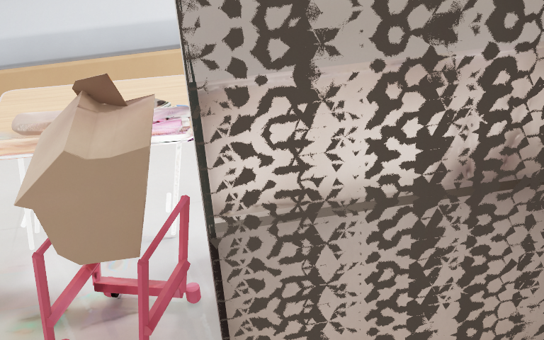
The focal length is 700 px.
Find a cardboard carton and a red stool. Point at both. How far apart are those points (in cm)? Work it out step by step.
Cardboard carton: pixel (85, 151), depth ≈ 174.8 cm
Red stool: pixel (149, 321), depth ≈ 199.6 cm
Gap across the image ≈ 49.1 cm
Depth gap = 199.6 − 174.8 = 24.8 cm
Total distance = √(gap across the image² + depth gap²) = √(49.1² + 24.8²) = 55.0 cm
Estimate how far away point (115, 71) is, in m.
3.486
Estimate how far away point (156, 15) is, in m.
3.409
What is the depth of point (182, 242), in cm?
217.9
